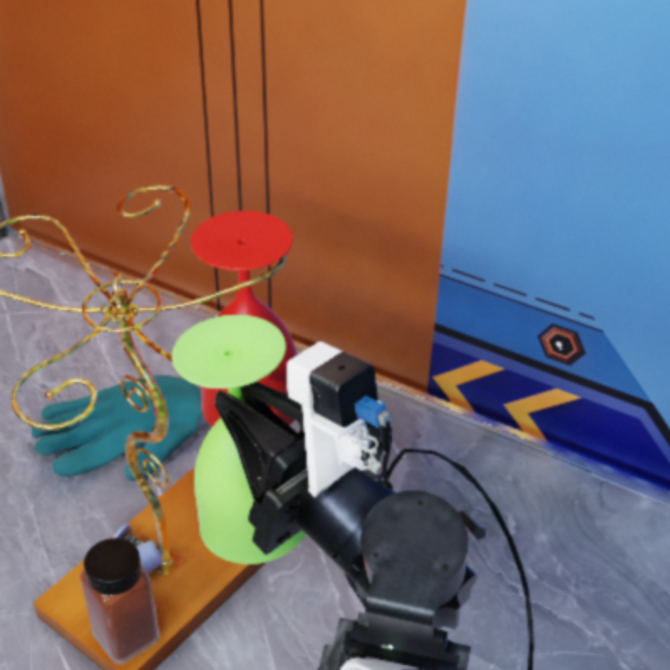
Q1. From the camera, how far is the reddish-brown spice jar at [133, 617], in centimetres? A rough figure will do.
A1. Somewhere near 91 cm.

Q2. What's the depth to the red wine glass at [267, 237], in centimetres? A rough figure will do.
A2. That's 84 cm.

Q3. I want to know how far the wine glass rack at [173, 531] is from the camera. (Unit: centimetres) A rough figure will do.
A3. Maybe 104 cm.

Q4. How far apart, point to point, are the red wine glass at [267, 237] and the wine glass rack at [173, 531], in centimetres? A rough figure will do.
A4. About 34 cm.

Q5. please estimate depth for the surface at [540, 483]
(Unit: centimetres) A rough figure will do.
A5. It's roughly 112 cm from the lens.

